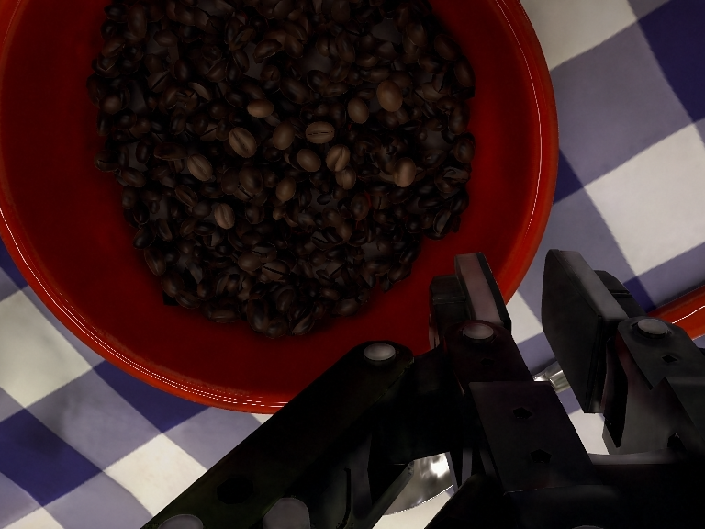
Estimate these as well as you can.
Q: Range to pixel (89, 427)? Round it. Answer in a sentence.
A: Its depth is about 30 centimetres.
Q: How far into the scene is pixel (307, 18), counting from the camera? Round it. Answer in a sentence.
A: I'd estimate 21 centimetres.
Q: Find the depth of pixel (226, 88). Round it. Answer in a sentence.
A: It's 22 centimetres away.
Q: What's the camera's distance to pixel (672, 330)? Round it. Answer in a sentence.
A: It's 12 centimetres away.
